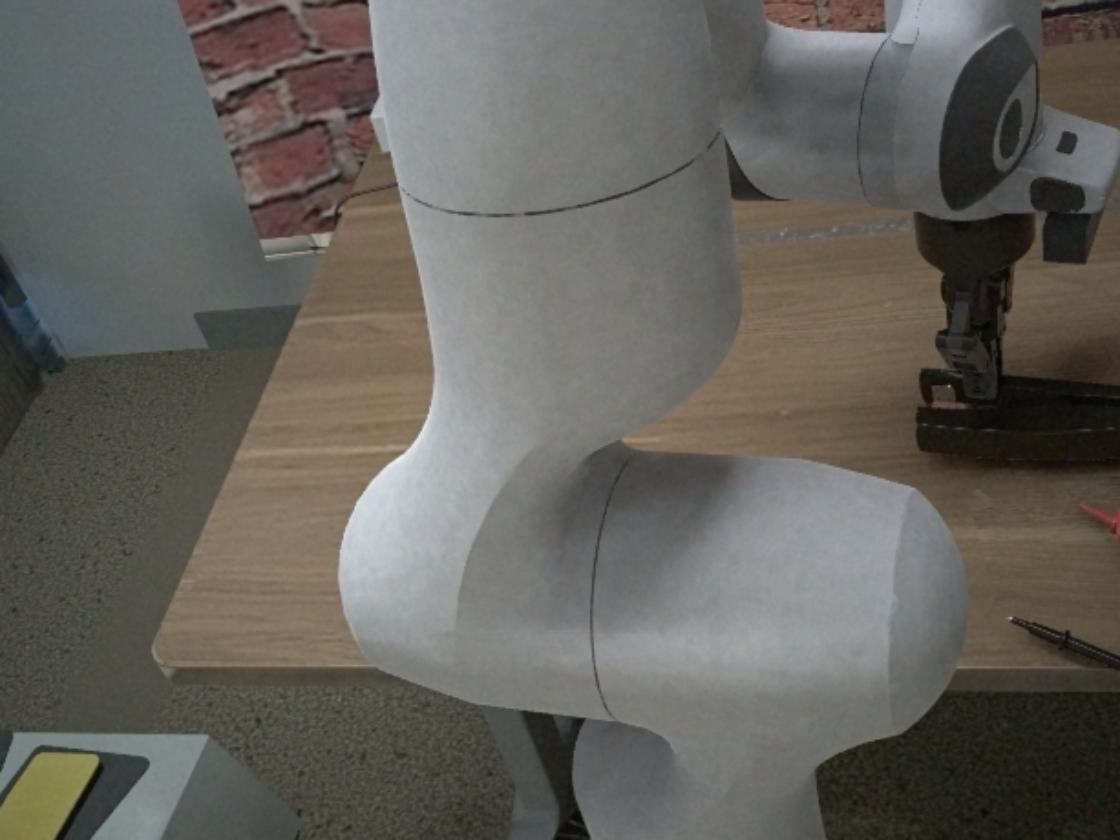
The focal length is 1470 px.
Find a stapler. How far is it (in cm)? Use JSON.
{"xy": [1077, 422], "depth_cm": 99.4}
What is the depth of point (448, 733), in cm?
207.6
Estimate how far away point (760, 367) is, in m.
1.171
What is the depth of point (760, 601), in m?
0.524
